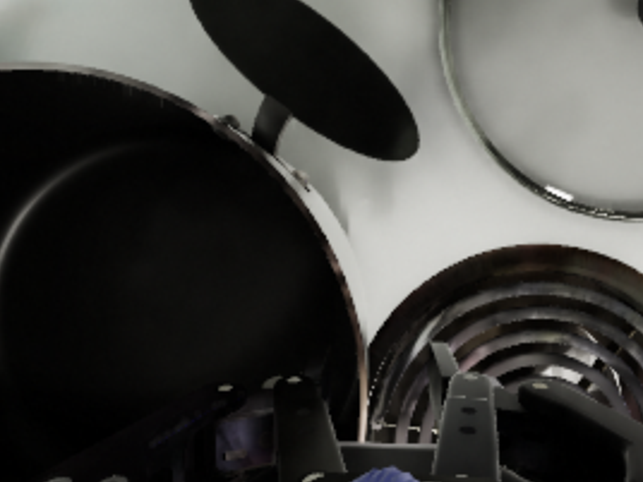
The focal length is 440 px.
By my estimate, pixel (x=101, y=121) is 232 mm from the camera.
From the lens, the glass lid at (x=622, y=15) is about 209 mm away.
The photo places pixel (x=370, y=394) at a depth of 270 mm.
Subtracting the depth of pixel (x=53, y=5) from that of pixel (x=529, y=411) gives -160 mm.
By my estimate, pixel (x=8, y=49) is 279 mm from the camera.
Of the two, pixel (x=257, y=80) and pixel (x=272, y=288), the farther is pixel (x=272, y=288).
